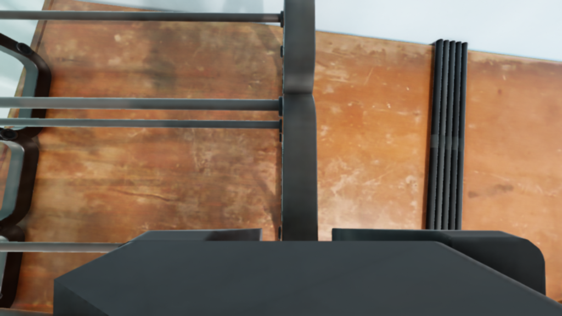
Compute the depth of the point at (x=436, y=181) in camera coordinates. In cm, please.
29.1 cm
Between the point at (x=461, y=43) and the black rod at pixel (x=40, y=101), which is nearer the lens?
The black rod at pixel (x=40, y=101)
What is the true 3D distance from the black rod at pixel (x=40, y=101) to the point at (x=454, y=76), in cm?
57.2 cm
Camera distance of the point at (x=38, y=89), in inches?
11.9 in
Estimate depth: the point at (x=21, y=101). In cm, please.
14.8 cm
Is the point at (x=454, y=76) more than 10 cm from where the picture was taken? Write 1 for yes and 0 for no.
1
